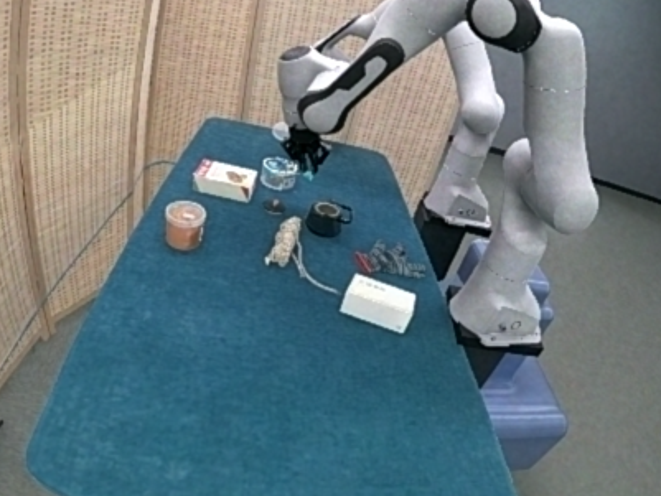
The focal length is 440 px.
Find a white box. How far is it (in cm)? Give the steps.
Location: (365, 302)
Edge pixels: (346, 291), (411, 315)
Size in pixels = sqrt((411 - 346)^2 + (315 - 291)^2) = 69 px
True size: about 13.3 cm
Distance = focal length * true size / size in pixels = 440 * 13.3 / 69 = 84.8 cm
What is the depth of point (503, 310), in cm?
80.8
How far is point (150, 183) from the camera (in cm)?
201.8
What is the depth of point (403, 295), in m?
0.841
